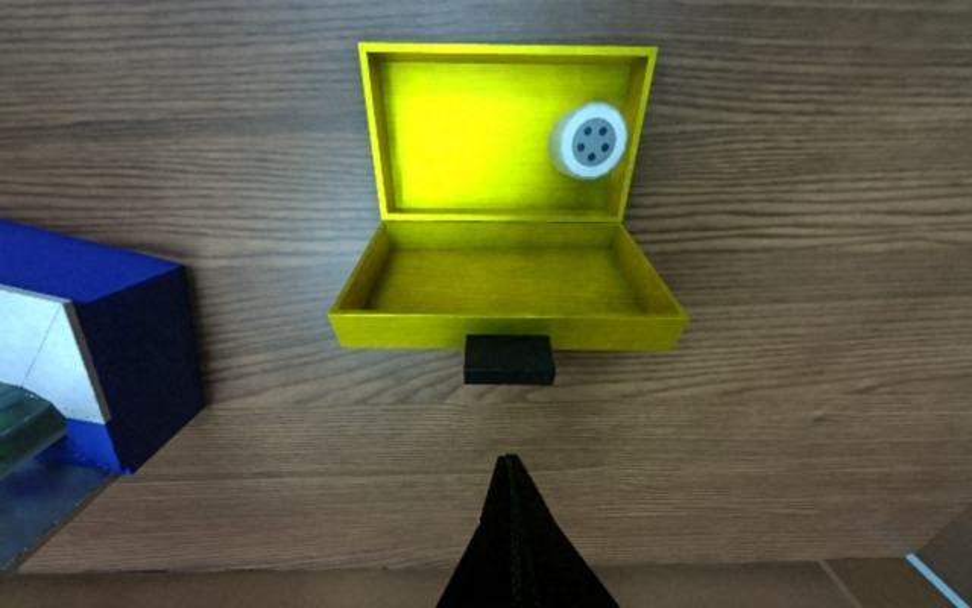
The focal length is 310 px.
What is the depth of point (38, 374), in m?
0.16
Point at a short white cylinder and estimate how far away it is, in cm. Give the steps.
Position in the image: (588, 157)
Edge pixels: (548, 136), (625, 145)
Apparent size = sqrt((625 - 548)**2 + (145 - 136)**2) = 78 px
Physical size ~ 3.6 cm
Depth = focal length * physical size / apparent size = 310 * 3.6 / 78 = 14.3 cm
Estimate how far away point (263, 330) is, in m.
0.22
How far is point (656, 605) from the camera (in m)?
0.33
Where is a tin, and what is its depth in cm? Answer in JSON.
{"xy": [445, 107], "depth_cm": 15.5}
